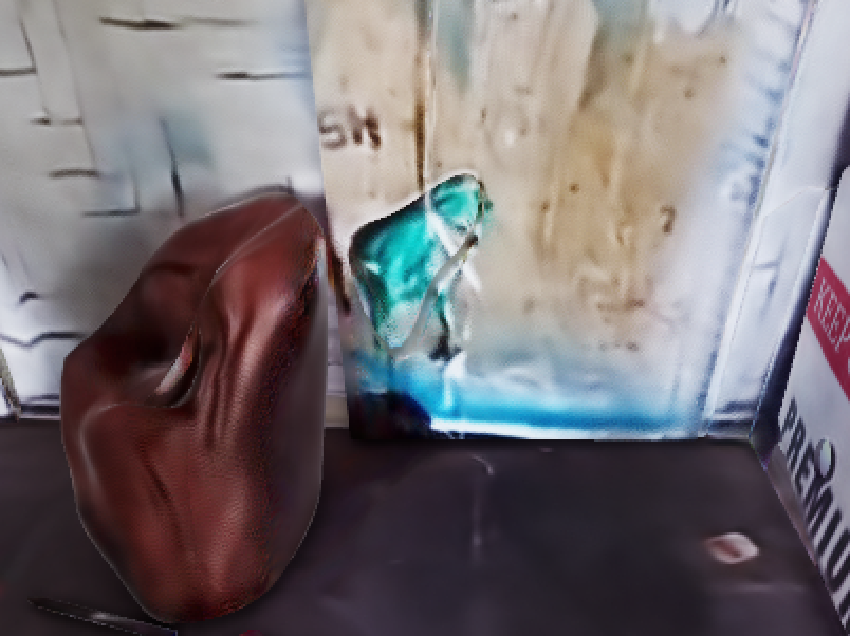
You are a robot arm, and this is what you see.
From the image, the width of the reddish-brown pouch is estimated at 18.1 centimetres.
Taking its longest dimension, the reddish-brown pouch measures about 28.4 centimetres.
